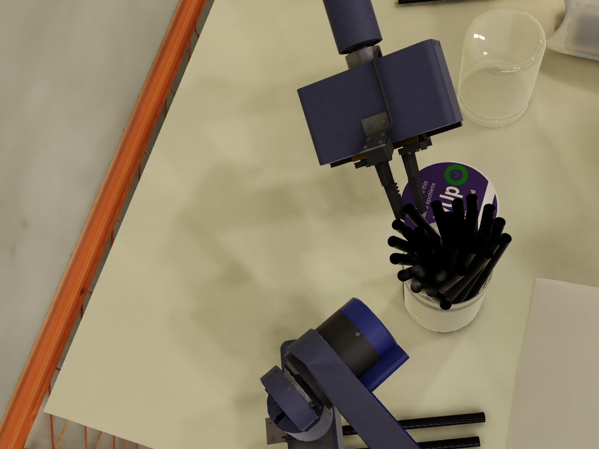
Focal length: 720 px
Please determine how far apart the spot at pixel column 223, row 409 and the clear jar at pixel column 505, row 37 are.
555 millimeters.

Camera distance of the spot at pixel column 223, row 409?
861 millimeters.

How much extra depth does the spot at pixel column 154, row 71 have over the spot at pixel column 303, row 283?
141 millimeters.

